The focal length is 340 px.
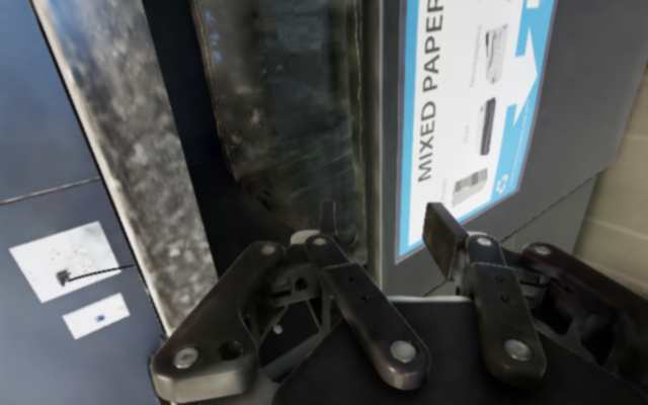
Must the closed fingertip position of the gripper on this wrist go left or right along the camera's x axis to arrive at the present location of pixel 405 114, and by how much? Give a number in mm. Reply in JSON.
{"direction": "right", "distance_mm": 37}

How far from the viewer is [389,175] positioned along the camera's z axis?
0.926ft

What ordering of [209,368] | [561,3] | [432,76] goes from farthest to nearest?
[561,3] → [432,76] → [209,368]

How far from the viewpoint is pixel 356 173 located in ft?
1.096

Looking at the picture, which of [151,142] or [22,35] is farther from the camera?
[22,35]

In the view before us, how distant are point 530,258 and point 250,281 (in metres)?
0.097

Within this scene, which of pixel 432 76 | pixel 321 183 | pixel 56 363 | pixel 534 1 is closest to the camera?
pixel 432 76

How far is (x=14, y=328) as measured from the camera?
692 millimetres

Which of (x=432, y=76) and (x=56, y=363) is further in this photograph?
(x=56, y=363)

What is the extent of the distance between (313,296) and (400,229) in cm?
20.3

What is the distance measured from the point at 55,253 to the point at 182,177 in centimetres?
71.3

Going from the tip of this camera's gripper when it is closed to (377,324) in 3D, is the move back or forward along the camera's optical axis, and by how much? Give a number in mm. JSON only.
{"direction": "back", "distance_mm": 92}

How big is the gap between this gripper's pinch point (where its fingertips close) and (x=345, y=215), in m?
0.280

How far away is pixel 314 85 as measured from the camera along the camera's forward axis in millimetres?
665

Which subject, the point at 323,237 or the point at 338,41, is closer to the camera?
the point at 323,237

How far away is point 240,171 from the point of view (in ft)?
2.036

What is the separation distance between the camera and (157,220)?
0.168 m

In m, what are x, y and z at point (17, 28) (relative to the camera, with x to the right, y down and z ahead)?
(-0.500, -0.284, 0.554)

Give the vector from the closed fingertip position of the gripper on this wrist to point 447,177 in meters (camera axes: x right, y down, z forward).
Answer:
(0.093, -0.032, 0.158)

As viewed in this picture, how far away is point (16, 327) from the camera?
69.3 cm

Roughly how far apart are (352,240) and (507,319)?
0.301 m

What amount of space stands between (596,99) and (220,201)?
2.051 feet

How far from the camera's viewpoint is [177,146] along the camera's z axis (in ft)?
0.531

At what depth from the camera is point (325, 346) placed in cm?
8.4

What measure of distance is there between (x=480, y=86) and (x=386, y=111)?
120mm

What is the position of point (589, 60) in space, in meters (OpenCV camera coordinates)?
(0.351, -0.188, 0.448)

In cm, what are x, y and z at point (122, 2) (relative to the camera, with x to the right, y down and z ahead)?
(-7.9, -7.8, 13.2)
